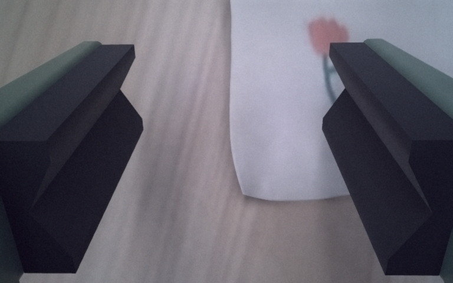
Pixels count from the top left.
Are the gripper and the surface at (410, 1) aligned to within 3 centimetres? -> No.
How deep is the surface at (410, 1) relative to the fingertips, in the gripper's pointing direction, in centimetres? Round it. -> It's 5 centimetres.
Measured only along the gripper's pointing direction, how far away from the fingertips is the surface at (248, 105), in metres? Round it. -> 0.03 metres or so.
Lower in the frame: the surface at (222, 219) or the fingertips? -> The surface at (222, 219) is lower in the frame.
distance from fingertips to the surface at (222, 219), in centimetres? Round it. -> Estimated at 5 centimetres.
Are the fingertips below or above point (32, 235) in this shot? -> In the shot, the fingertips are above point (32, 235).
